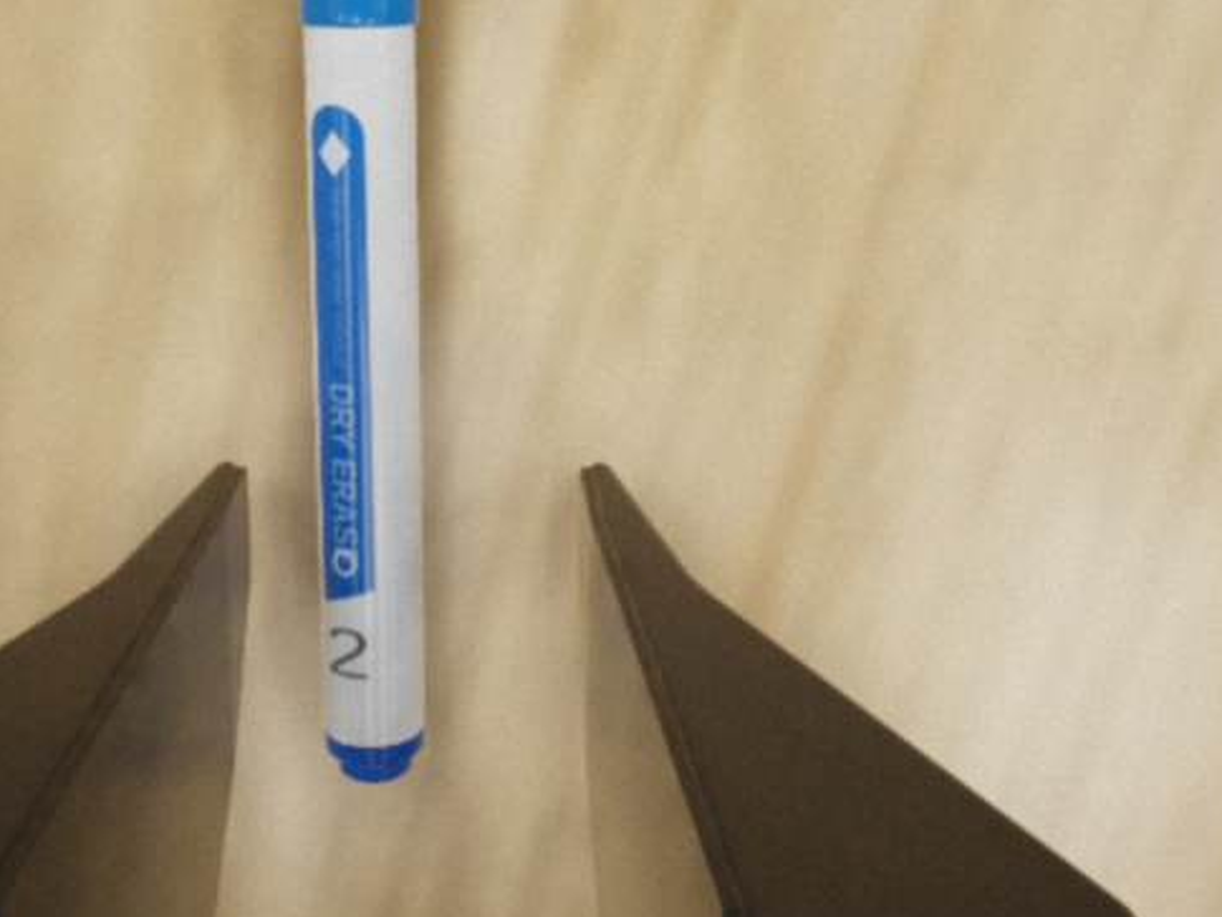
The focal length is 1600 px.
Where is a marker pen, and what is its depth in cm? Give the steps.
Pixel: (367, 559)
Opposite edges: (358, 28), (380, 783)
Size in pixels = √((380 - 358)² + (783 - 28)²) = 755 px
True size ≈ 7.3 cm
Distance from the camera = focal length · true size / size in pixels = 1600 · 7.3 / 755 = 15.5 cm
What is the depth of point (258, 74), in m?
0.152
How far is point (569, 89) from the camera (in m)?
0.152
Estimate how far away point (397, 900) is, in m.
0.170
